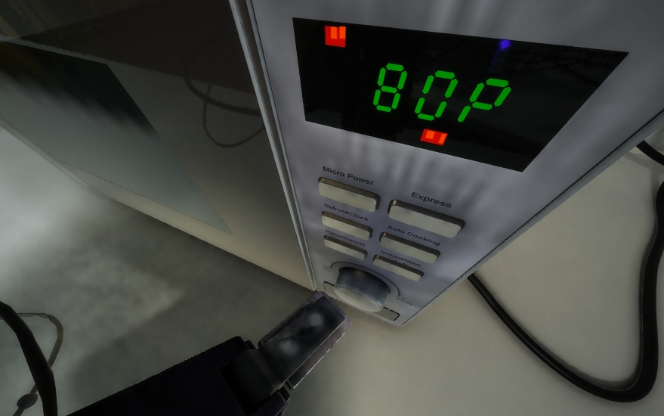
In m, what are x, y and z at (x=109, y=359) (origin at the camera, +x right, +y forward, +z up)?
(-0.200, 0.199, -0.135)

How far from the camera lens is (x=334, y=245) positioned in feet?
0.42

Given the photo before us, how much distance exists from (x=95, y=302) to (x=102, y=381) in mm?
78

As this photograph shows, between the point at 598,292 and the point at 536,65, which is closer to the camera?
the point at 536,65

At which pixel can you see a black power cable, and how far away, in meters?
(636, 389), 0.187 meters

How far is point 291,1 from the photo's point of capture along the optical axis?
0.05 metres

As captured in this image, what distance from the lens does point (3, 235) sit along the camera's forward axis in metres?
0.27

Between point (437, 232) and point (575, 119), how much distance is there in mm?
45

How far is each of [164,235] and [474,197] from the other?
0.31 m

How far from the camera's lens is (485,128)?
0.180 feet

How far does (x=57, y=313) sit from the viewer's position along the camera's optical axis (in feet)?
0.73

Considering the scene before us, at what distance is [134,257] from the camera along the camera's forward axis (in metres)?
0.26

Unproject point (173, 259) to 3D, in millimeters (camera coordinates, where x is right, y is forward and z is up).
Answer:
(-175, 254, -58)

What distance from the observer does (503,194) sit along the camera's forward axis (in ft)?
0.22

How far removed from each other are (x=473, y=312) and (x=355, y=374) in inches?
4.61

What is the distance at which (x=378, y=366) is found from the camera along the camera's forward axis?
0.653 feet

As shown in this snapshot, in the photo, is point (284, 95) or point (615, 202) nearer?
point (284, 95)

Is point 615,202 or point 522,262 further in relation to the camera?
point 615,202
